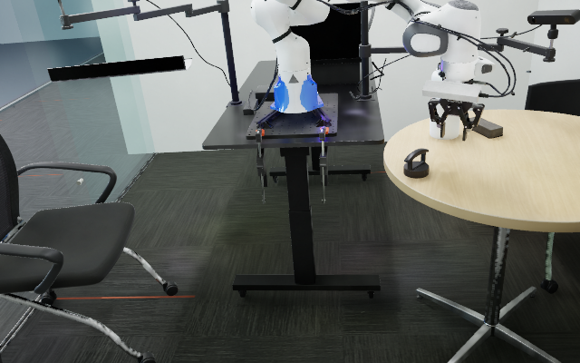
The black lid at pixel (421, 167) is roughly 0.06 metres across.
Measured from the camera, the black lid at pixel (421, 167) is 1.39 metres away.
